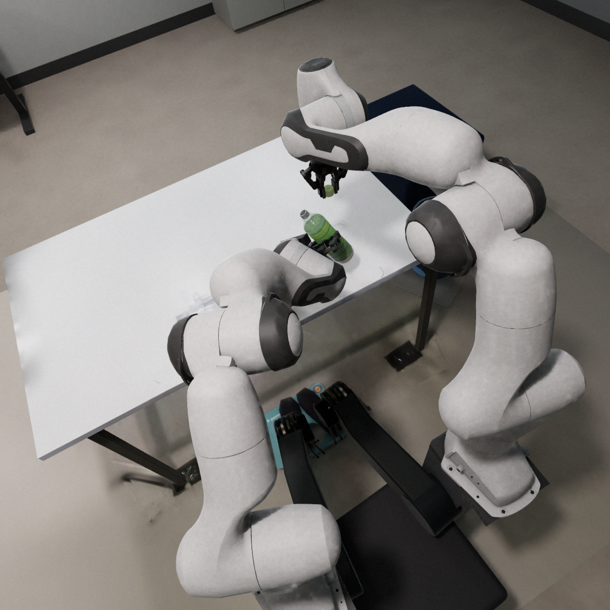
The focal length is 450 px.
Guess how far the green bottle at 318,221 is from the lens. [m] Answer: 1.24 m
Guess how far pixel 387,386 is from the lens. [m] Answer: 2.00 m
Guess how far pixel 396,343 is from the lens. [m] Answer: 2.12 m
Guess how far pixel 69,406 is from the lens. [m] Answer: 1.28 m
